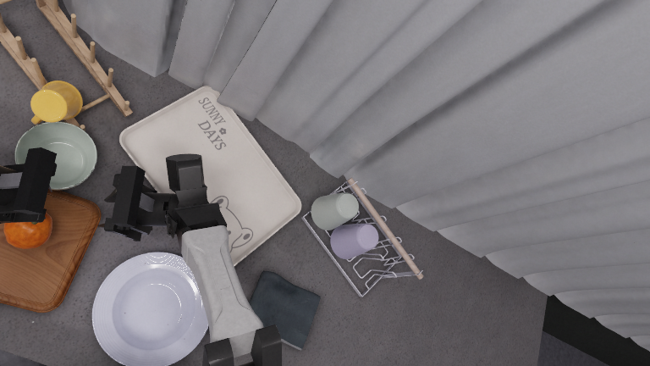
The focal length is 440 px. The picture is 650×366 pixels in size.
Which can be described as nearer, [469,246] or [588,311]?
[469,246]

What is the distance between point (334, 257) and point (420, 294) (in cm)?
26.9

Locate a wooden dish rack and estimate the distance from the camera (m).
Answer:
(59, 19), 0.908 m

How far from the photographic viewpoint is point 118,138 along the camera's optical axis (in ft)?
3.18

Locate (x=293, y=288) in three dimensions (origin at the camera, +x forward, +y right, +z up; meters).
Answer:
(1.043, -0.074, -0.247)

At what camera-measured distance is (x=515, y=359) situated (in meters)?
1.28

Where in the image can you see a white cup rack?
(367, 206)

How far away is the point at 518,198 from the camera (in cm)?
98.3

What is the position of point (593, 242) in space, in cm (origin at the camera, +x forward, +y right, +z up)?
(106.4, 64.3, -14.3)

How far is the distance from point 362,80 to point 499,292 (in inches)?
32.95

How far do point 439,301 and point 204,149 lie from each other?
739 mm

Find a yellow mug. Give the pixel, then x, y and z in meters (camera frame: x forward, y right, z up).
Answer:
(46, 101), at (0.823, -0.514, 0.151)

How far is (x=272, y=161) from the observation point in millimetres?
1108

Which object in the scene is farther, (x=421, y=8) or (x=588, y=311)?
(x=588, y=311)

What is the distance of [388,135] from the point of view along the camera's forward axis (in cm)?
95.1

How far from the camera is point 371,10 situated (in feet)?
2.21

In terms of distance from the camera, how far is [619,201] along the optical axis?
0.88 m

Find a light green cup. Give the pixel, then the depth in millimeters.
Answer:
(338, 210), 987 millimeters

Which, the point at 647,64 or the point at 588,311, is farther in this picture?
the point at 588,311

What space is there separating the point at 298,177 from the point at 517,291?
2.503 feet

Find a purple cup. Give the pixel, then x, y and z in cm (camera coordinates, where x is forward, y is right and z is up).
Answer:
(366, 237), at (100.1, 9.2, -12.3)

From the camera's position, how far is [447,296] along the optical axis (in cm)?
123.1
